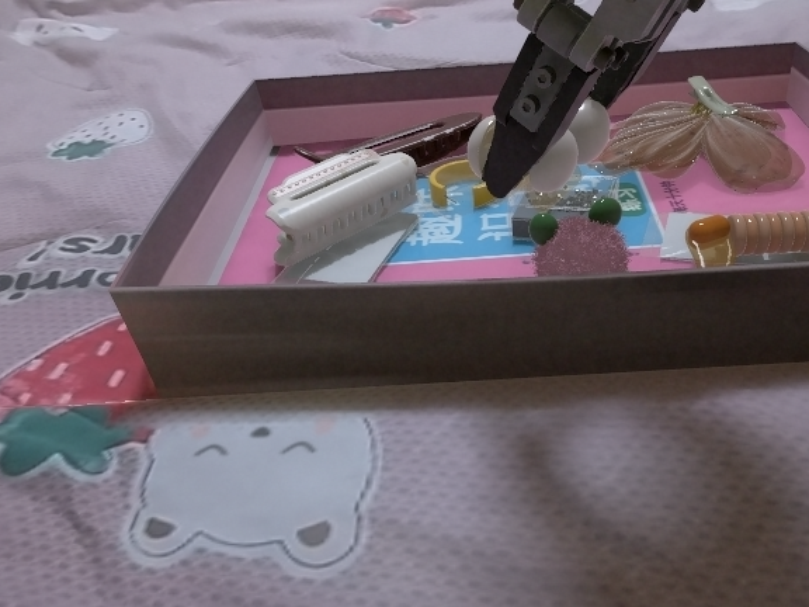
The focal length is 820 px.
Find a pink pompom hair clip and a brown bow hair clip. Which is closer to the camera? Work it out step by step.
Pink pompom hair clip: at (568, 247), depth ≈ 31.1 cm
Brown bow hair clip: at (652, 139), depth ≈ 39.9 cm
Depths: 31.1 < 39.9
Closer to the camera: pink pompom hair clip
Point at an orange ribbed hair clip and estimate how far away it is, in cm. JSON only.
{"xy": [808, 232], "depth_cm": 32.0}
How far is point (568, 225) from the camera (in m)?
0.318
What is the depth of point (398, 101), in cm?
48.9
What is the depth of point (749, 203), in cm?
37.9
